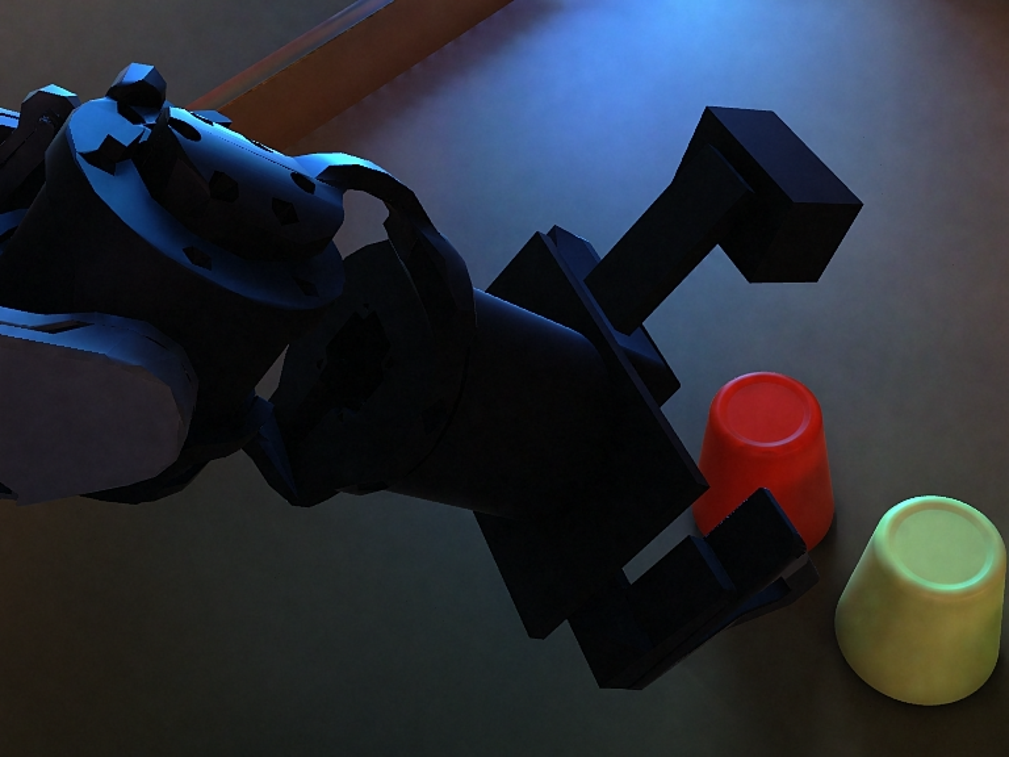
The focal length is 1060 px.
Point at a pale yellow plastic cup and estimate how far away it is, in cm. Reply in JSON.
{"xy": [928, 620], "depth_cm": 46.3}
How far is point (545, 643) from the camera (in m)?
0.563
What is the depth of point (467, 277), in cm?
24.0
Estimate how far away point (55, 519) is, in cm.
67.2
